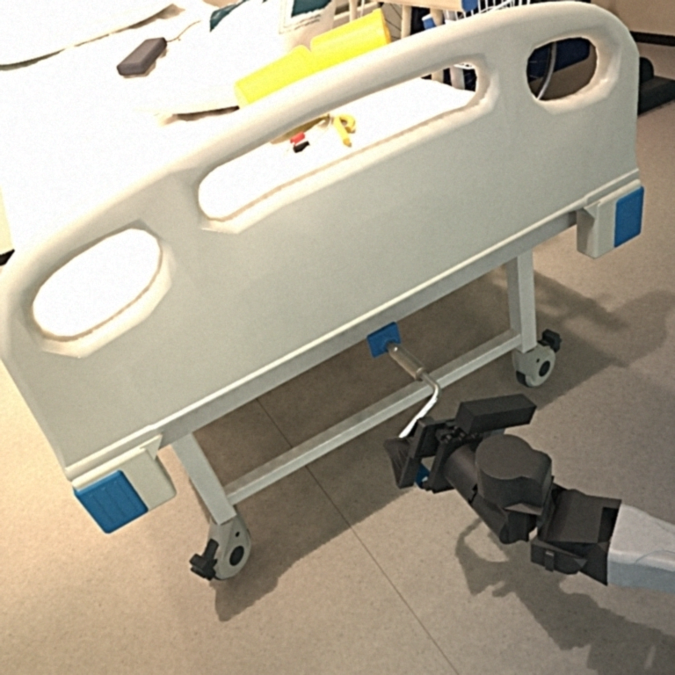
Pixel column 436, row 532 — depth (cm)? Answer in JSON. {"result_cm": 117.2}
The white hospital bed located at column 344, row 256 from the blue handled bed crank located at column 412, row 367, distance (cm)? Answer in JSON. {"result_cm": 20.6}
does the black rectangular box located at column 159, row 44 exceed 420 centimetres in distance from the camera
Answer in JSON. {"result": false}
